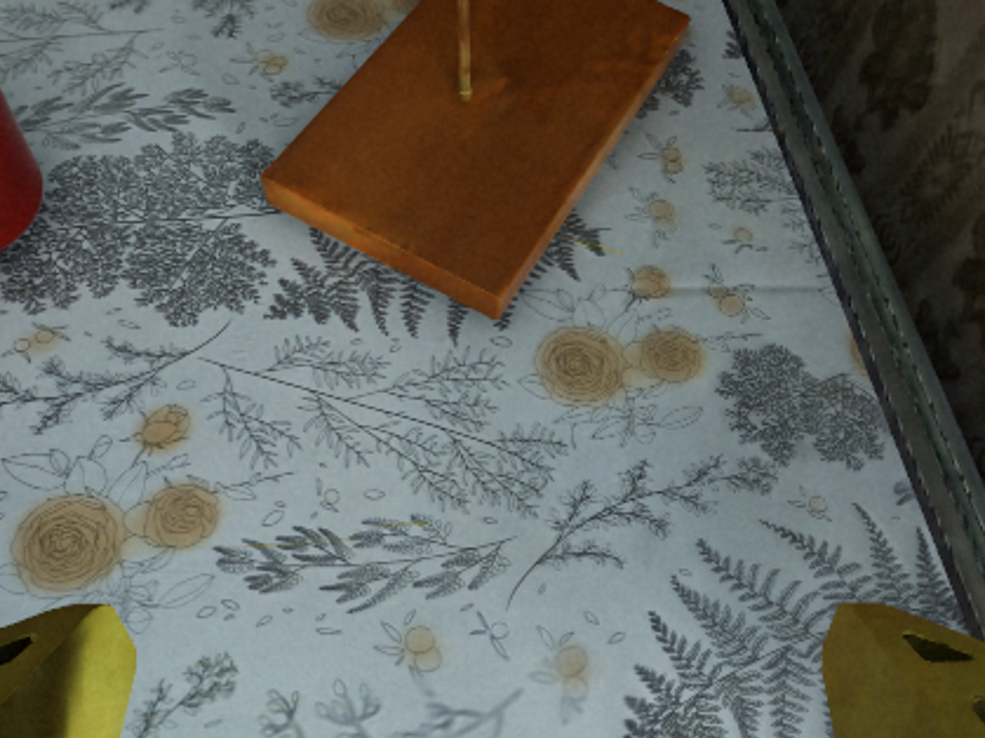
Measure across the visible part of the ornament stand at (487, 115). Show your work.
Real size ≈ 12.7 cm
Edges: (380, 43), (589, 184)
Size in the image = √((589 - 380)² + (184 - 43)²) = 252 px
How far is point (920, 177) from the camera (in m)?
0.450
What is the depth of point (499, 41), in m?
0.428
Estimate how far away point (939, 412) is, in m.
0.438
